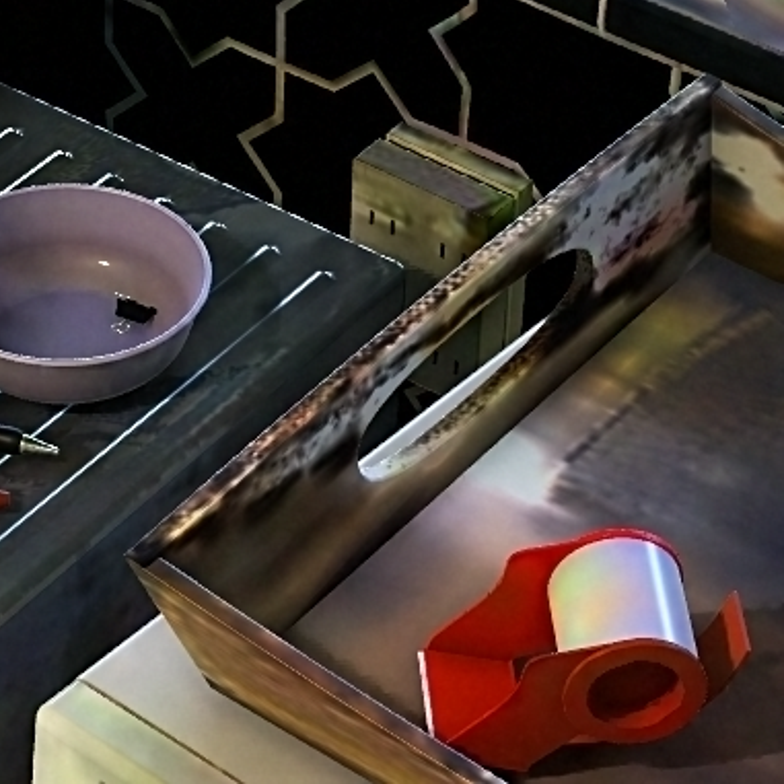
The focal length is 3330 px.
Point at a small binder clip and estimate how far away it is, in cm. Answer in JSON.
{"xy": [126, 307], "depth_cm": 138.4}
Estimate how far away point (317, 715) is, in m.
1.10
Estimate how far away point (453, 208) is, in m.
1.53
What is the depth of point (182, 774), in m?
1.12
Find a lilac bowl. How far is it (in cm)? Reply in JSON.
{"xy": [15, 293], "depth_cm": 139.6}
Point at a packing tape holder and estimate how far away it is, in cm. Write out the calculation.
Position in the image: (599, 579)
Endpoints: (422, 685), (740, 607)
Size in pixels = √((740 − 422)² + (685 − 607)²) = 327 px
Real size ≈ 11.1 cm
Distance from the camera = focal length × real size ÷ size in pixels = 3330 × 11.1 ÷ 327 = 113.0 cm
